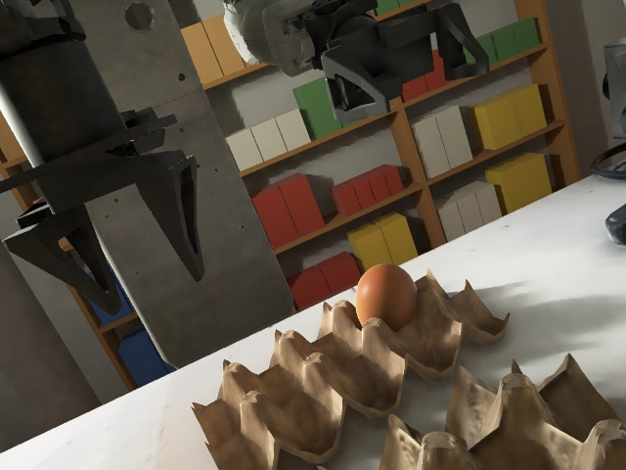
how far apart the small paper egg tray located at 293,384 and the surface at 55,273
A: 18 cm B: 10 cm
A
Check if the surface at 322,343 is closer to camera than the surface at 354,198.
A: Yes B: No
A
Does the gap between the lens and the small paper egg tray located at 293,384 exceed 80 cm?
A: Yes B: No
B
